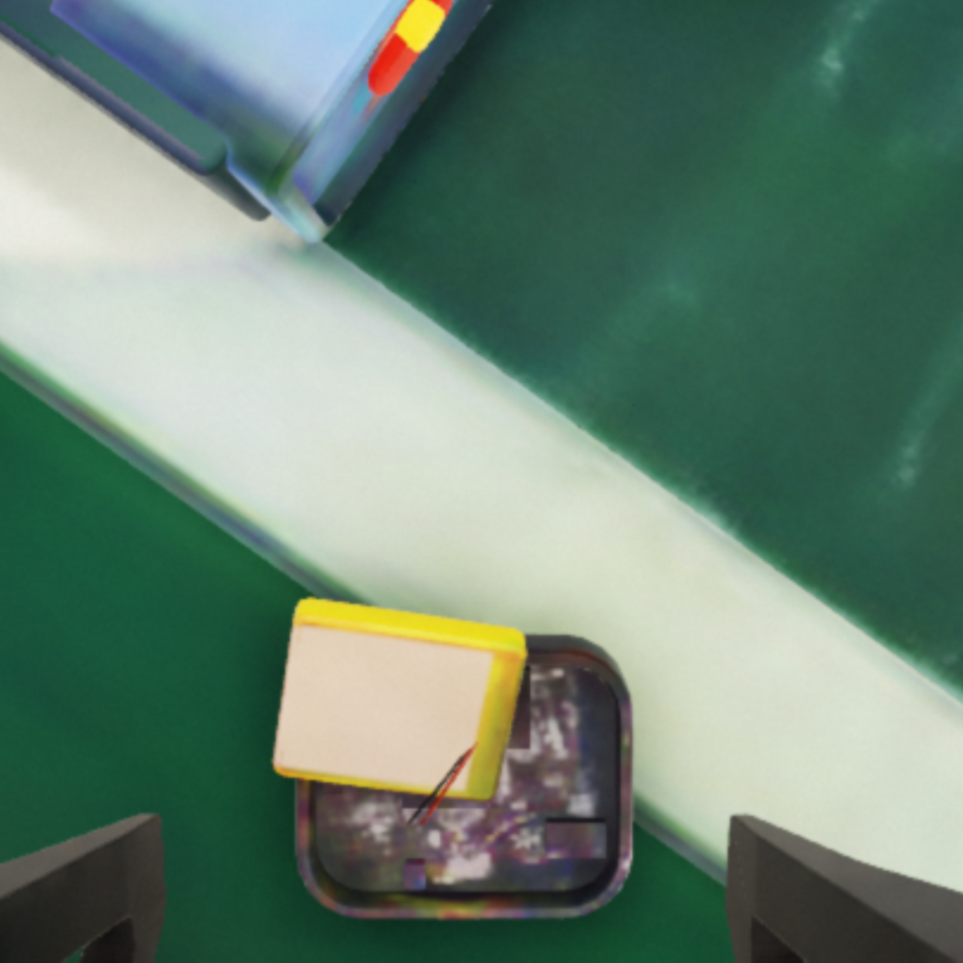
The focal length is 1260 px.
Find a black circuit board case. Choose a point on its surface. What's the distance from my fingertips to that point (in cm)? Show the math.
Where the fingertips would meet: at (445, 859), depth: about 16.5 cm
Black circuit board case: at (419, 773), depth: about 18.4 cm
Ahead = object depth - fingertip depth = 18.4 - 16.5 = 1.9 cm
Right of the fingertips: about -0.4 cm
Down from the fingertips: about -0.5 cm
Straight-line distance = sqrt(ahead^2 + right^2 + down^2) = sqrt(1.9^2 + (-0.4)^2 + (-0.5)^2) = 2.0 cm
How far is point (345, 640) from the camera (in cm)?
17.8
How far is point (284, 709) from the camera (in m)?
0.181
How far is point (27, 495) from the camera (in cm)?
20.1
